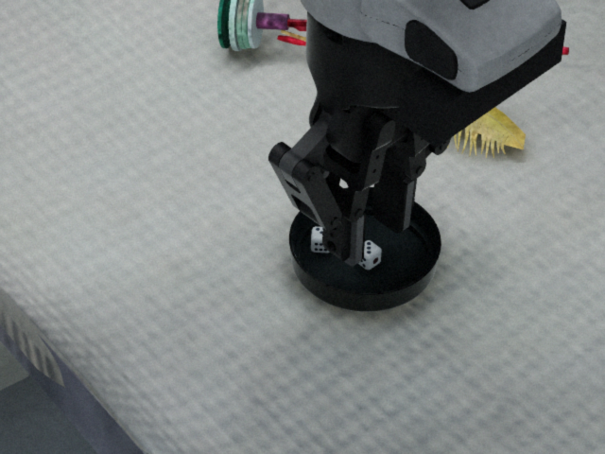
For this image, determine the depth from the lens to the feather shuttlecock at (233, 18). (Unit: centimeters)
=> 140 cm
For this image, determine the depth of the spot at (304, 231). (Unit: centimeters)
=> 131 cm
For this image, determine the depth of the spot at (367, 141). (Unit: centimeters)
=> 120 cm
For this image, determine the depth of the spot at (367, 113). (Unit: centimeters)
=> 119 cm
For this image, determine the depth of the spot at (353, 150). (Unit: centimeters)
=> 120 cm
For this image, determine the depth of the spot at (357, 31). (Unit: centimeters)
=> 113 cm
